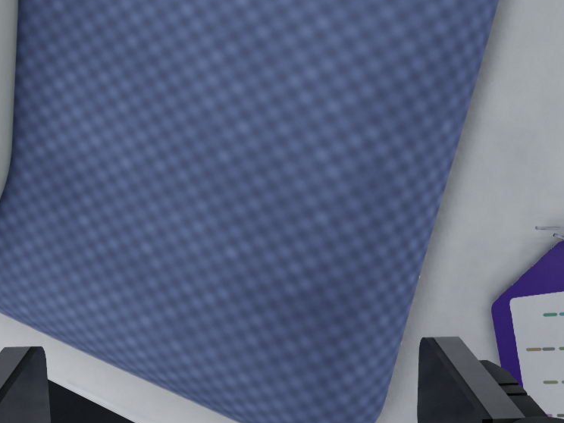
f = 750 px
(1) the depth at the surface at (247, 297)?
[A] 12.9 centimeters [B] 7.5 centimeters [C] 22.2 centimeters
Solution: C
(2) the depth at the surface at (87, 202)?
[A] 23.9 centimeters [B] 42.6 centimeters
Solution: A
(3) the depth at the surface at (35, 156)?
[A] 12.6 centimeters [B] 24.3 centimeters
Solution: B
